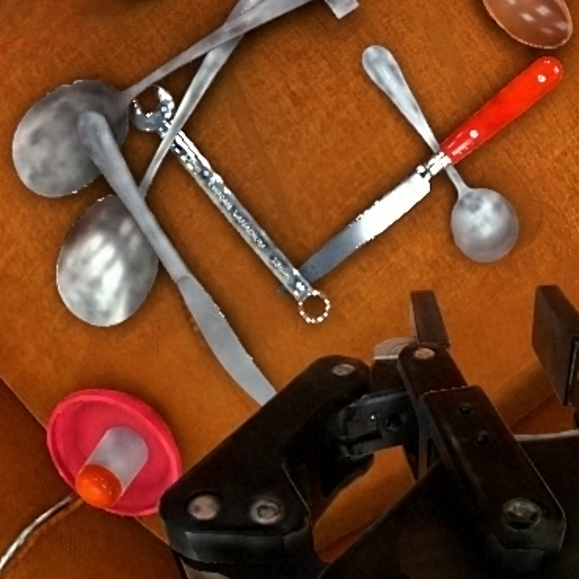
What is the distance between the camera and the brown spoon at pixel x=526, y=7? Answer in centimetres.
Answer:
Approx. 26.6 centimetres
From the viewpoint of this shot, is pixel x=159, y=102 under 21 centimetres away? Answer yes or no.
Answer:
No
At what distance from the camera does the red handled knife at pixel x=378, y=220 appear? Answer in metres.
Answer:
Approx. 0.304 metres
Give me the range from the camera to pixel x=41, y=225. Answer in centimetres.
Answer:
Approx. 33.3 centimetres
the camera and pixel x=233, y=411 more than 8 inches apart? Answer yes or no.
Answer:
Yes
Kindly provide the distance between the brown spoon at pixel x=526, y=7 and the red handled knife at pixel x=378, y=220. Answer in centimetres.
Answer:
Approx. 15.5 centimetres
